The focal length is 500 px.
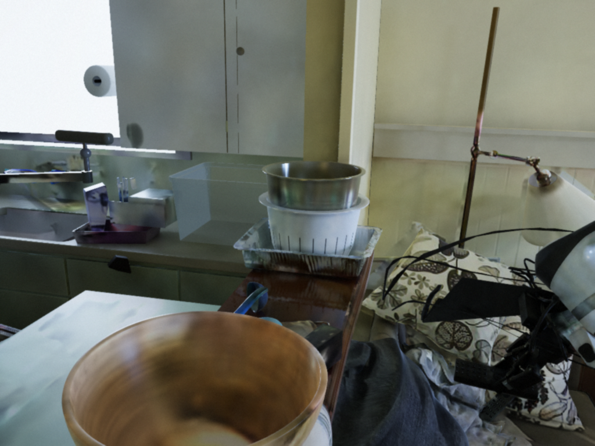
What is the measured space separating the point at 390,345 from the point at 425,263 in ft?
1.201

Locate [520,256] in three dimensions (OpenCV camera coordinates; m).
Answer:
(0.909, 0.136, 2.053)

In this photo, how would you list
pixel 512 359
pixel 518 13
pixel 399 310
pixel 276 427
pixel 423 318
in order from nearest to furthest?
pixel 276 427 → pixel 512 359 → pixel 423 318 → pixel 399 310 → pixel 518 13

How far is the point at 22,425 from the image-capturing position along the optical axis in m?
0.896

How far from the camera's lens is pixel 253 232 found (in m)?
1.274

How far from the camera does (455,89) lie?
1.938 metres

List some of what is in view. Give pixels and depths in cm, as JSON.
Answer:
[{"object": "metallic bowl", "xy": [342, 194], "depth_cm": 111.3}, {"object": "rectangular tray", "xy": [257, 250], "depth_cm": 114.3}]

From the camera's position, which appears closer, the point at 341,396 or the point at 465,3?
the point at 341,396

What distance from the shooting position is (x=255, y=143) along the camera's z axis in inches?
70.08

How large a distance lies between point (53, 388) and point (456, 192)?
1.600m

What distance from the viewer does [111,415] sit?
1.919 ft

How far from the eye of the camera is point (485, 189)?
2.013m

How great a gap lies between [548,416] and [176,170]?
1745mm

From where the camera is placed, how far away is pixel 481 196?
79.66 inches

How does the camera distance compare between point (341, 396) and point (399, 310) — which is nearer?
point (341, 396)

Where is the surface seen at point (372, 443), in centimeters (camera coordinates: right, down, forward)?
(16.6, 48.6, 111.1)

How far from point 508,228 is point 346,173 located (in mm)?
1072

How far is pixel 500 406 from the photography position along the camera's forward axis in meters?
1.578
